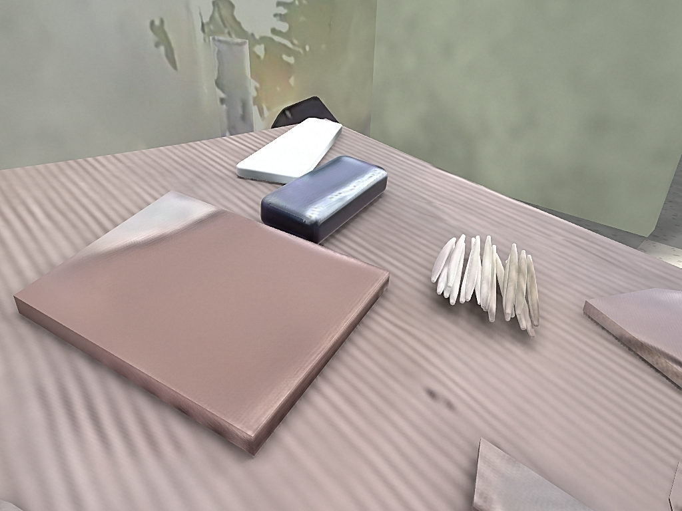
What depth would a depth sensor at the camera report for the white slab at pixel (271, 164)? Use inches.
About 18.8 inches

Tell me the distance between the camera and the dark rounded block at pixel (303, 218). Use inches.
About 13.7 inches

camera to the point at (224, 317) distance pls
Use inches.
About 10.1 inches

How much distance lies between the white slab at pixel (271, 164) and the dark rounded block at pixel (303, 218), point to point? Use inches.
About 5.9 inches

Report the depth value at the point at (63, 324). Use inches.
About 9.4 inches

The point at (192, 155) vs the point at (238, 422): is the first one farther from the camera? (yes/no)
Yes

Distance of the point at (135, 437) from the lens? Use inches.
About 7.8 inches

